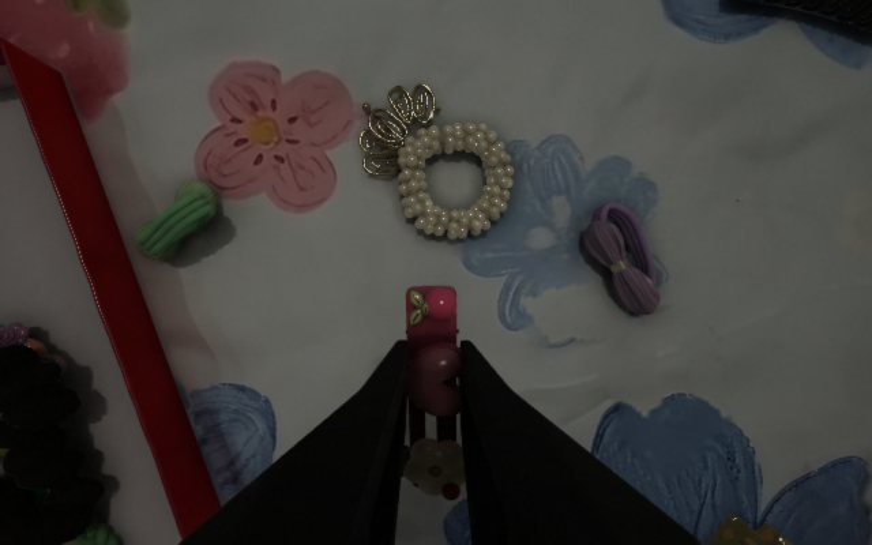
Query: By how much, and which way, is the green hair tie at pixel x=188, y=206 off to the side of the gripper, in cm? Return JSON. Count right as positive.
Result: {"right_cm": -10.8}
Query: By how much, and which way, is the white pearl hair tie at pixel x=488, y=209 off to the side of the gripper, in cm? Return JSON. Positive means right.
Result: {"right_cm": 2.8}
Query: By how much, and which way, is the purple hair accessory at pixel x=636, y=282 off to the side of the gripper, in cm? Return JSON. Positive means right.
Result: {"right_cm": 10.2}
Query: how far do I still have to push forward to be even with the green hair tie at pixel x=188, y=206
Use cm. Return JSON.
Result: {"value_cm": 7.2}
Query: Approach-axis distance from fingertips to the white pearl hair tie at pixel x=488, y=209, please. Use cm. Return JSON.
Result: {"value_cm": 9.2}
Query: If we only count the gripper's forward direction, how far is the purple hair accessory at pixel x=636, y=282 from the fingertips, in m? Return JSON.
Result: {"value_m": 0.070}
